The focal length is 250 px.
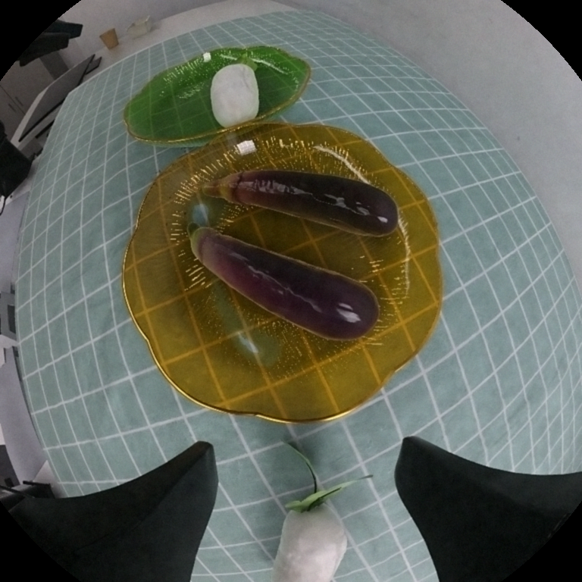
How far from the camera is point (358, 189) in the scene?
0.545ft

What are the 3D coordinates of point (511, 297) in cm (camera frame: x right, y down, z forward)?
(24.1, 0.7, 19.4)

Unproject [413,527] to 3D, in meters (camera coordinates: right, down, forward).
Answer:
(0.121, 0.233, 0.142)

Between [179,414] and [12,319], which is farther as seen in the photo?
[12,319]

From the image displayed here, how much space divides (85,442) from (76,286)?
0.169 meters

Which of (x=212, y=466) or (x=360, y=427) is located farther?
(x=360, y=427)

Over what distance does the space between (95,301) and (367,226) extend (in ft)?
0.857

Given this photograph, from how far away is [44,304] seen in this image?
194mm

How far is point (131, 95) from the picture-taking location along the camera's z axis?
0.923 ft

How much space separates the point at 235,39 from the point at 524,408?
78.9 cm

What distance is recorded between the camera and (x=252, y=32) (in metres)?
0.337

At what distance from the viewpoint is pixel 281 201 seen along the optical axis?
0.186m

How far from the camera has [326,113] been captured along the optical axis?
0.248 metres

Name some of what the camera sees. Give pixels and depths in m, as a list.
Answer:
- white radish (317, 560): 0.098 m

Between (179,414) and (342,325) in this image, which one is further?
(179,414)

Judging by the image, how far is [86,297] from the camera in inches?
7.74

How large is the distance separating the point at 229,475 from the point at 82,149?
0.492 m

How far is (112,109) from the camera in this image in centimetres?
27.6
